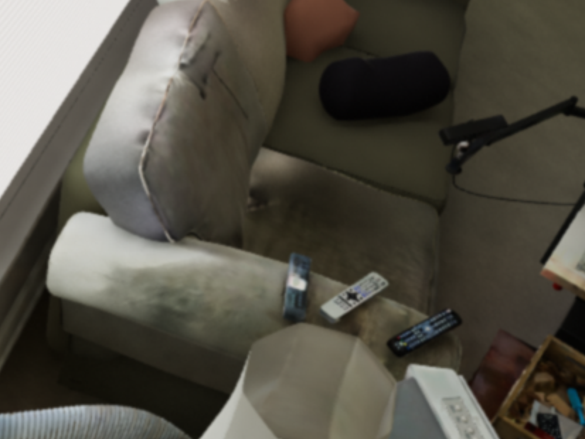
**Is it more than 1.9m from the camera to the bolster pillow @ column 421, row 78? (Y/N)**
Y

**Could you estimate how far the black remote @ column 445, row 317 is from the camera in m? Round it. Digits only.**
2.2

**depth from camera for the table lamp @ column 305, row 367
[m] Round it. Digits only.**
1.4

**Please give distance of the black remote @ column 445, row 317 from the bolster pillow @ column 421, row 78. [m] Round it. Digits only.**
1.1

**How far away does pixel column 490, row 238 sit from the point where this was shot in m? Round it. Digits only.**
3.5

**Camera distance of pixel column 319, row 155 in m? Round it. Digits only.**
3.0

